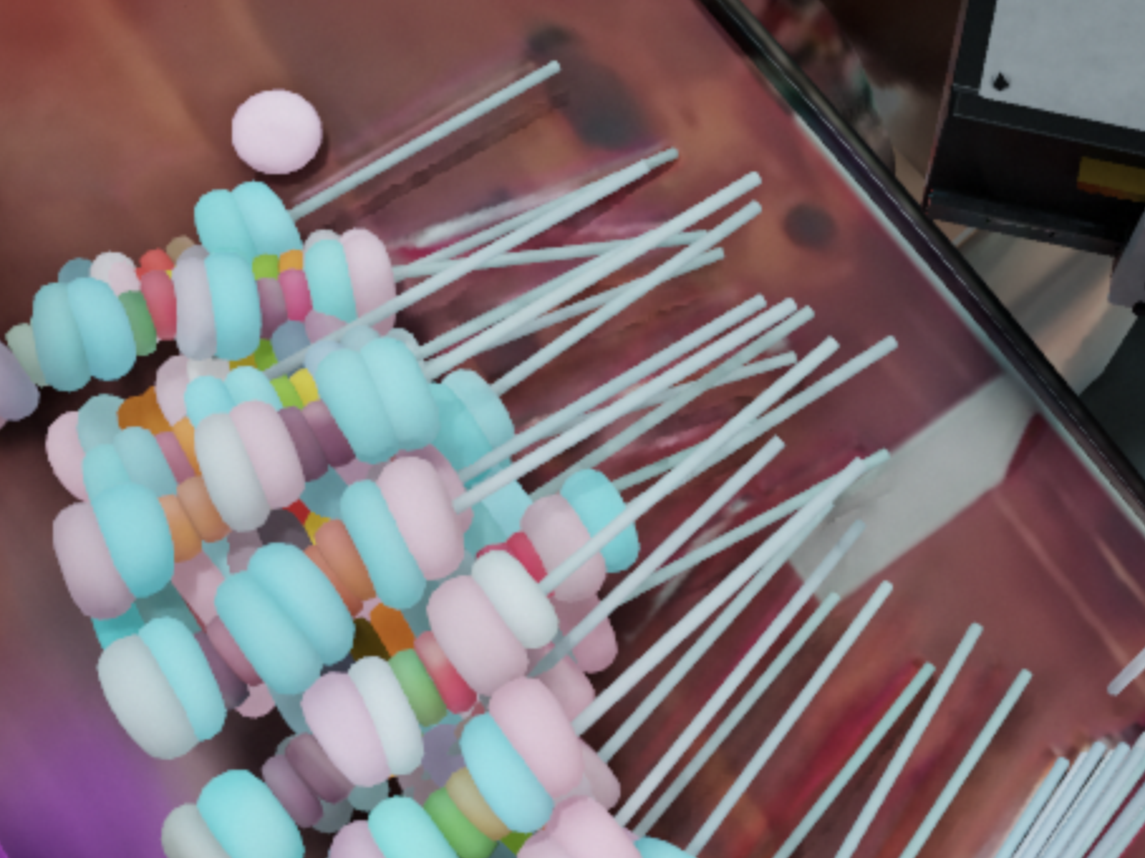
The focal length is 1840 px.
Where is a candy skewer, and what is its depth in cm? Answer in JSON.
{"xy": [213, 836], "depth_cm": 38.9}
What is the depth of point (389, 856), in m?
0.388
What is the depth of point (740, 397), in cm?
50.5
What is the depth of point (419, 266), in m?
0.485
